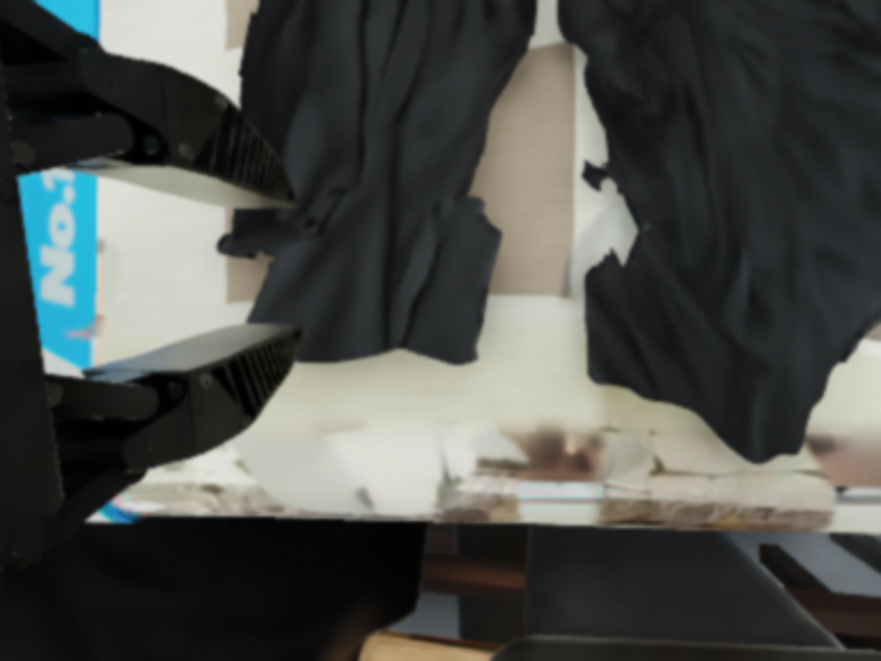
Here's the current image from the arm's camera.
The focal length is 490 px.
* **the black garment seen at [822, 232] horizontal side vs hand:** right
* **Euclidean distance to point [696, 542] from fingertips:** 367 millimetres
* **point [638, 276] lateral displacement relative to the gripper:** 153 millimetres right
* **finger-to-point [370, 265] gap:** 116 millimetres
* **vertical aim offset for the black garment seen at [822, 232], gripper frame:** 16 millimetres up
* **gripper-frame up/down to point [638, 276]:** 7 millimetres down
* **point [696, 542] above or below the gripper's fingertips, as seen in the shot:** below
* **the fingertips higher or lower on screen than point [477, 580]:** higher
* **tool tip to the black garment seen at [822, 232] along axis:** 116 millimetres
